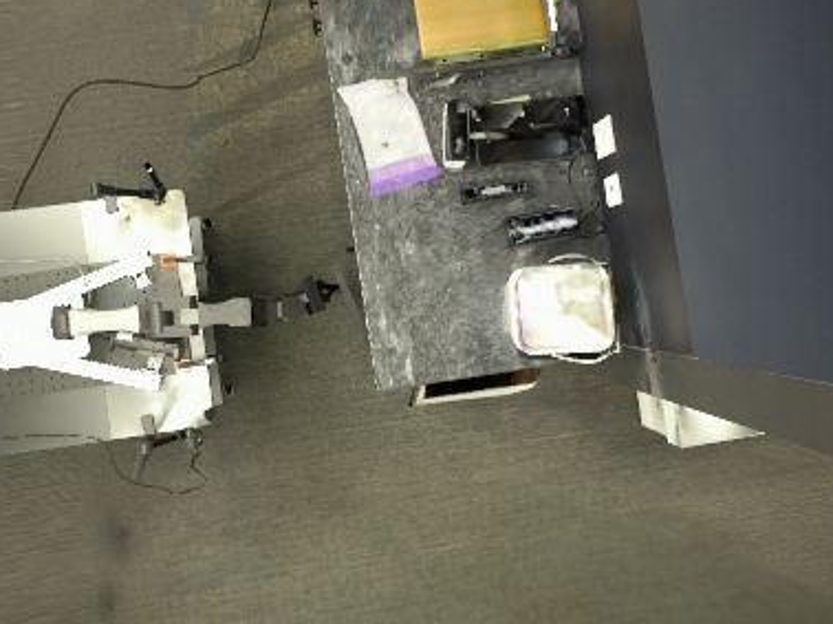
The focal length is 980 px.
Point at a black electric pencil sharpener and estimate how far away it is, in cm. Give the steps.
Pixel: (558, 219)
Edges: (505, 234), (576, 220)
Apparent size = √((576 - 505)² + (234 - 220)²) = 72 px
Actual size ≈ 17.3 cm
Depth = focal length · actual size / apparent size = 980 · 17.3 / 72 = 235.5 cm
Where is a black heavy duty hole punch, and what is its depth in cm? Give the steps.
Pixel: (547, 131)
Edges: (473, 133), (585, 122)
Apparent size = √((585 - 473)² + (133 - 122)²) = 113 px
Actual size ≈ 27.8 cm
Depth = focal length · actual size / apparent size = 980 · 27.8 / 113 = 241.1 cm
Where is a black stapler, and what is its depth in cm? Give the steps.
Pixel: (507, 188)
Edges: (460, 196), (528, 185)
Apparent size = √((528 - 460)² + (196 - 185)²) = 69 px
Actual size ≈ 17.0 cm
Depth = focal length · actual size / apparent size = 980 · 17.0 / 69 = 241.4 cm
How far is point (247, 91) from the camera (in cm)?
324.5
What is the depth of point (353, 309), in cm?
242.1
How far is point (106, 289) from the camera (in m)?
2.445
